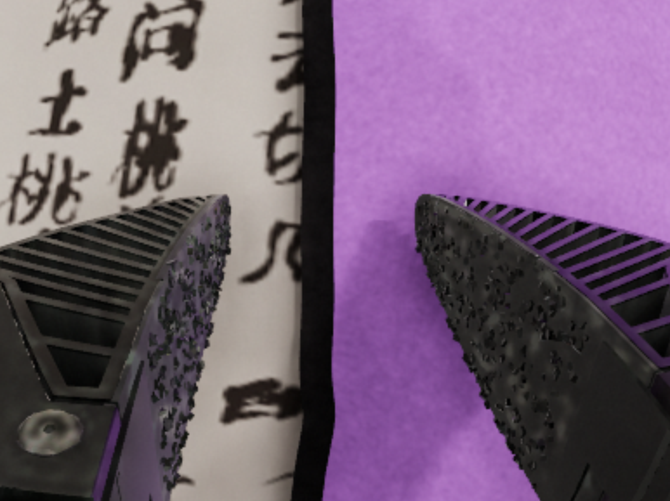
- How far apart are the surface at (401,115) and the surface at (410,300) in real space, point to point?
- 39 mm.
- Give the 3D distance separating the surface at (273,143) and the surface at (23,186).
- 61 mm.
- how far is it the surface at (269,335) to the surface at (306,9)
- 72 mm.
